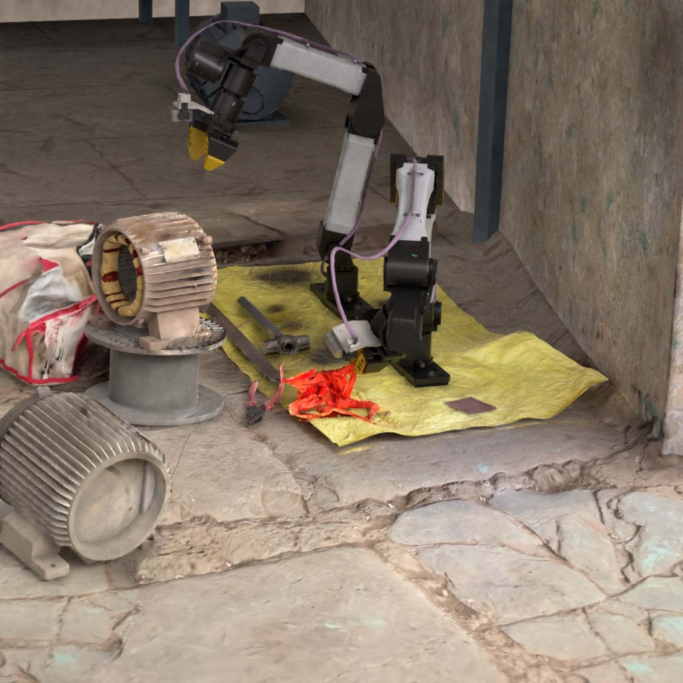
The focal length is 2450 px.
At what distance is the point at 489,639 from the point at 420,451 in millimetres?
619

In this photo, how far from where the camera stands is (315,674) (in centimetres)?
333.6

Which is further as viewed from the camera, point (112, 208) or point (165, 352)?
point (112, 208)

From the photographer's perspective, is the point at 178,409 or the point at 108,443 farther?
the point at 178,409

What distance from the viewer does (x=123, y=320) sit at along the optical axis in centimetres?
416.8

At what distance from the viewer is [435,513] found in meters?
3.839

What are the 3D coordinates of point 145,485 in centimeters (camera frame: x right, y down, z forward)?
(-29.1, 21.4, 362.3)

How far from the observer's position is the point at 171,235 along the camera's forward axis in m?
4.118

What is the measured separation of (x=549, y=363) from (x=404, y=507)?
0.613 m

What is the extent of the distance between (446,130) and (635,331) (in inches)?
64.61

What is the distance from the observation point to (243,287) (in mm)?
4871

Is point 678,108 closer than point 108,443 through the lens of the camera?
No

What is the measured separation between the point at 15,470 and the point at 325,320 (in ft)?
4.038

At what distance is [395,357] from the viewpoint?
409.2 centimetres

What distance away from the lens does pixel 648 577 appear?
3.694 metres

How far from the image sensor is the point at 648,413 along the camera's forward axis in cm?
410.1

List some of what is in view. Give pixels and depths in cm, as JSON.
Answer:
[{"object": "motor housing", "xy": [84, 457], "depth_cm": 351.6}, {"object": "motor stator", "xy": [160, 274], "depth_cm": 409.4}, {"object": "red handled pliers", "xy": [253, 419], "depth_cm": 419.5}, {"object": "steel hammer", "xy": [275, 347], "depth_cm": 451.7}, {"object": "long saw blade", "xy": [227, 325], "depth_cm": 464.9}, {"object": "red cloth", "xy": [311, 396], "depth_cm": 419.7}]

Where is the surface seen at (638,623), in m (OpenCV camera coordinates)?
(0.433, 0.412, 3.569)
